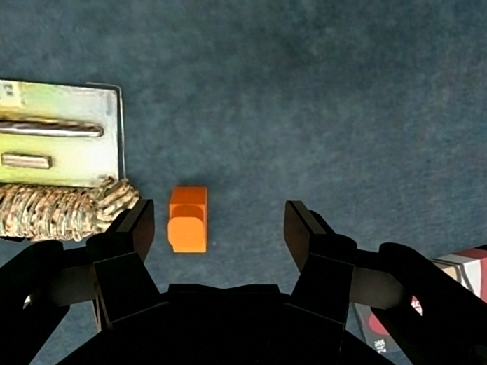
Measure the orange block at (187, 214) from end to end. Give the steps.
Real size ≈ 6.4 cm
Opposite edges: (187, 187), (187, 252)
Size in the image = 252 − 187 = 65 px
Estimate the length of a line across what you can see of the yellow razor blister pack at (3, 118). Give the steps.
Real size ≈ 9.5 cm
Opposite edges: (0, 181), (6, 80)
Size in the image = √((6 − 0)² + (181 − 80)²) = 101 px
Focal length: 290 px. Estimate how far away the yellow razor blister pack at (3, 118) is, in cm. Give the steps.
Distance from the camera = focal length × real size / size in the image = 290 × 9.5 / 101 = 27.3 cm
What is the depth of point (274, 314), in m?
0.071
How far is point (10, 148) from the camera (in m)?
0.260
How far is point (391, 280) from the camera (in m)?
0.094
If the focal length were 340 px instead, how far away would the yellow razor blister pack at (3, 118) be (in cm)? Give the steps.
Distance from the camera = focal length × real size / size in the image = 340 × 9.5 / 101 = 32.0 cm
